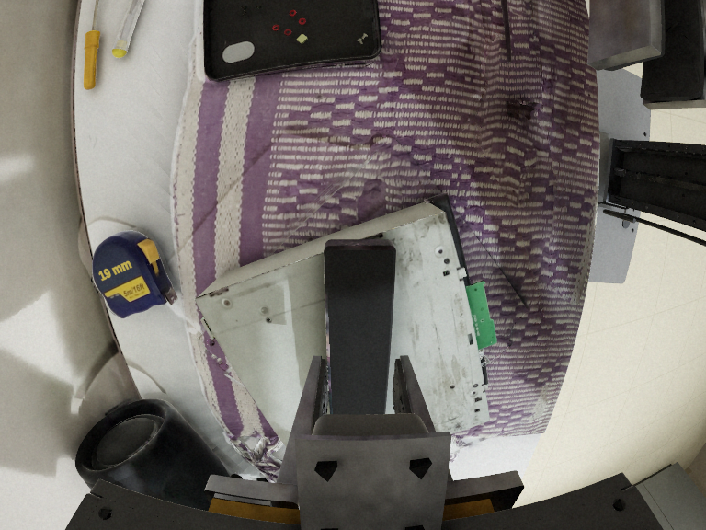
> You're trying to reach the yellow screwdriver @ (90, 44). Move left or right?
From what I can see, left.
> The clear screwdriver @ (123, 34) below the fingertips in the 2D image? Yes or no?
No.
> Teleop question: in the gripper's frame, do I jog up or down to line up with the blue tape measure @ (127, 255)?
Shift up.
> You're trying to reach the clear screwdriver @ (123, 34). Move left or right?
From what I can see, left.
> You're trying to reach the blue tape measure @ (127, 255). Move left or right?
From what I can see, left.
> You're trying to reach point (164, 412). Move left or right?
From what I can see, left.
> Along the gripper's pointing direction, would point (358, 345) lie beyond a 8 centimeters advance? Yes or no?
No.
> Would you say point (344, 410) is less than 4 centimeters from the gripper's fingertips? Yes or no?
No.
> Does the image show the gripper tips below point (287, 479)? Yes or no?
No.
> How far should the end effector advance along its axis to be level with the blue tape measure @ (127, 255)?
Around 6.7 centimeters forward.
